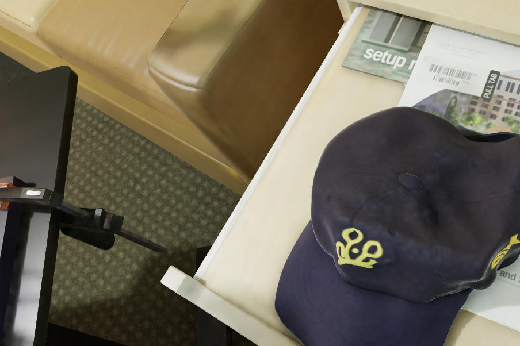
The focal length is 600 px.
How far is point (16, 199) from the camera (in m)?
0.608
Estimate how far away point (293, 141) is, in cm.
64.0
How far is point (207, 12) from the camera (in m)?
0.779
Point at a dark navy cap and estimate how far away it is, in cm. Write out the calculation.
Location: (406, 243)
Opposite edges: (310, 218), (494, 280)
Size in pixels = √((494 - 310)² + (280 - 218)²) = 194 px
Physical size ≈ 15.4 cm
Depth = focal length × physical size / size in pixels = 600 × 15.4 / 194 = 47.6 cm
